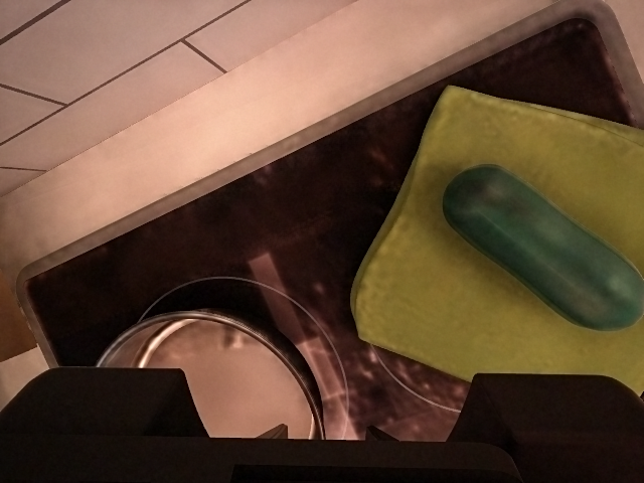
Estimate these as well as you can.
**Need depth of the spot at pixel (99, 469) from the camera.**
The depth is 1.5 inches.

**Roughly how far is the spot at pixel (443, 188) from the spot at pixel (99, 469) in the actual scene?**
About 5.2 inches, straight-line.

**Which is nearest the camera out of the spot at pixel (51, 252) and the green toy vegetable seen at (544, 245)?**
The green toy vegetable seen at (544, 245) sits closer.

